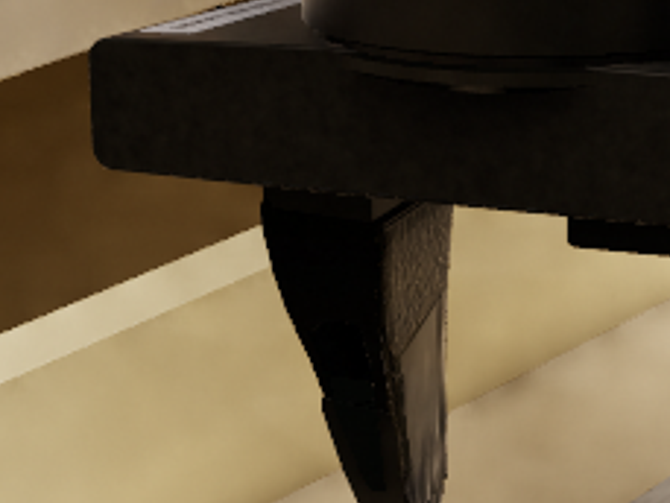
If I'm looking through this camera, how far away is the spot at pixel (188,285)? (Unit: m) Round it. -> 0.30
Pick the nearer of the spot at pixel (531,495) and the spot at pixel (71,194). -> spot at pixel (531,495)
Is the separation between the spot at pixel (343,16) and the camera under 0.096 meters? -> no
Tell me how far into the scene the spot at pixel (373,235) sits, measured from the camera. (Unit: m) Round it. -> 0.20
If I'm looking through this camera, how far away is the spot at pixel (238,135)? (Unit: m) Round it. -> 0.19
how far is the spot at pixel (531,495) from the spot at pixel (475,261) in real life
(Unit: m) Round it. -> 0.05
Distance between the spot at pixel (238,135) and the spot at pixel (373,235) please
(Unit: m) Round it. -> 0.02
